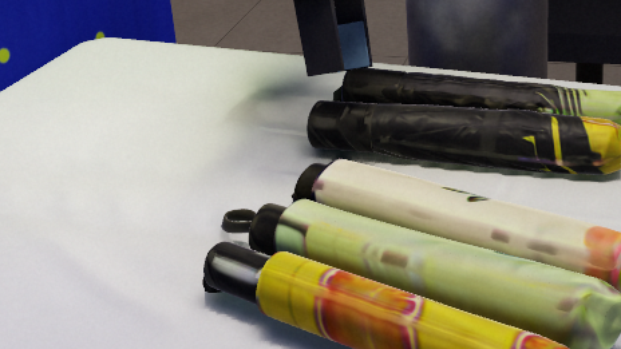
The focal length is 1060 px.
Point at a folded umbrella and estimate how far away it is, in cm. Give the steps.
Pixel: (507, 133)
Edges: (462, 164), (467, 107)
Apparent size = sqrt((467 - 462)^2 + (164 - 107)^2) = 57 px
True size: about 4.8 cm
Depth = focal length * true size / apparent size = 1060 * 4.8 / 57 = 89.3 cm
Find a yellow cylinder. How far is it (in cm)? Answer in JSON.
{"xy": [304, 305], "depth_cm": 66.4}
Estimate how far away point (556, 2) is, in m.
1.989
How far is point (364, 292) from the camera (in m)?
0.652
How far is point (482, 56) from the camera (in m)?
1.114
